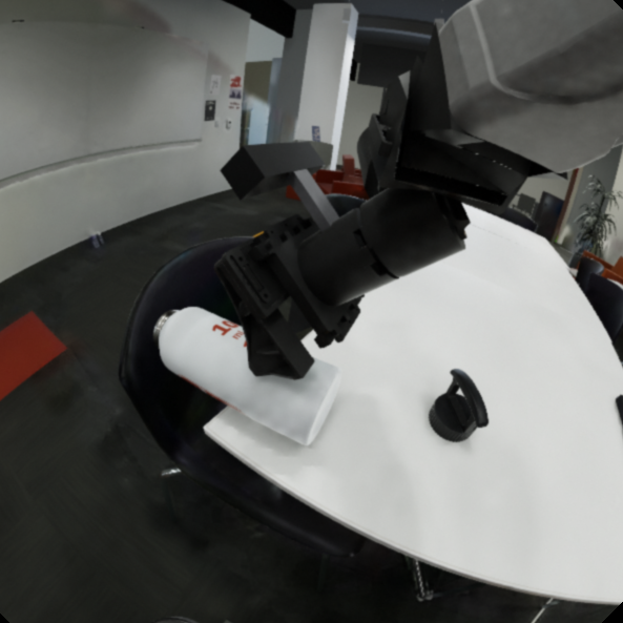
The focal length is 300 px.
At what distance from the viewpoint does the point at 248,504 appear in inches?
17.77

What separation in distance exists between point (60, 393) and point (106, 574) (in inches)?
32.92

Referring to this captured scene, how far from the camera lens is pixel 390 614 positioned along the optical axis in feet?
1.79

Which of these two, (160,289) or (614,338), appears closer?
(160,289)

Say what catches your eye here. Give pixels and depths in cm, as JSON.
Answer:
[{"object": "black bottle lid", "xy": [455, 414], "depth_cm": 33.6}, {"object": "white water bottle", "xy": [223, 362], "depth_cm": 29.3}]

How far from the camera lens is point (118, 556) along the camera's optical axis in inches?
22.19

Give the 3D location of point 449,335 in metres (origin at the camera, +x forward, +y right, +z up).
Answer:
(0.518, 0.257, -0.046)

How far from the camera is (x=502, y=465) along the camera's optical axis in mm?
293

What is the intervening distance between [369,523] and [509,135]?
0.32 metres

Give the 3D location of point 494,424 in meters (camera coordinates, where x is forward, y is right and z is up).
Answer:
(0.350, 0.260, -0.162)

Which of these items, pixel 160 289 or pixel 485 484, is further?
pixel 160 289

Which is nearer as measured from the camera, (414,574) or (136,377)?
(136,377)

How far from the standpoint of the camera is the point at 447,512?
0.25 meters

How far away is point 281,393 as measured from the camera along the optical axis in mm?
272

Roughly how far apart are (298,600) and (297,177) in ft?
3.32

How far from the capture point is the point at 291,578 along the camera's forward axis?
641 mm

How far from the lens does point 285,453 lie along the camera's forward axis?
0.30 m
